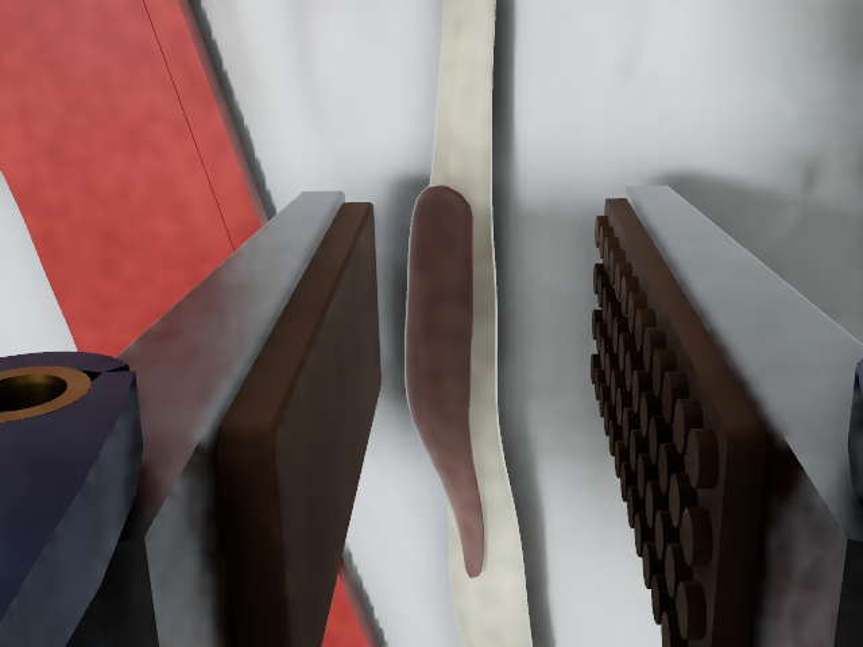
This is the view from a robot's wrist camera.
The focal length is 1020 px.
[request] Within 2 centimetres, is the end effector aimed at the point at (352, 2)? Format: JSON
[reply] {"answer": false}
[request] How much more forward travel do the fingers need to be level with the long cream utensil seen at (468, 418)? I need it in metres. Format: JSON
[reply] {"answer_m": 0.010}
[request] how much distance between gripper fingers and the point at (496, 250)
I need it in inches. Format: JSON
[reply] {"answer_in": 0.9}
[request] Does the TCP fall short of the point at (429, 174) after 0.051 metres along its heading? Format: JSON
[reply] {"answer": false}
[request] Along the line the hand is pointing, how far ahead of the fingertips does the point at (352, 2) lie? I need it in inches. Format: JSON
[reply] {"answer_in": 0.9}
